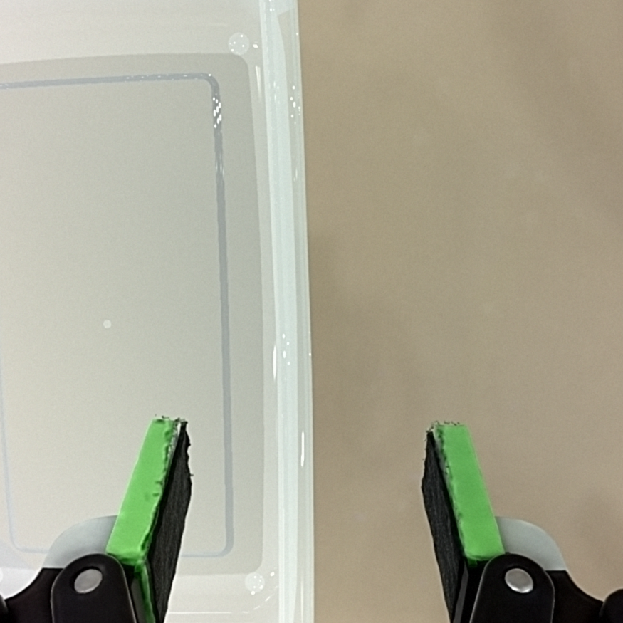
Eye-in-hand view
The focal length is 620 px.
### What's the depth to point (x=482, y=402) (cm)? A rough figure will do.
29 cm.

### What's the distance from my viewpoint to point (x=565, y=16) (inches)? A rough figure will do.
11 in.

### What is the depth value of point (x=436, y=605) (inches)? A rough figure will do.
12 in.

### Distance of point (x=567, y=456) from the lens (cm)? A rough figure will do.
29 cm.

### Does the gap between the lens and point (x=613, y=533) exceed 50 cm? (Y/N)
N.

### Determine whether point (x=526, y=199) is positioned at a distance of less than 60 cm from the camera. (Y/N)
Y.

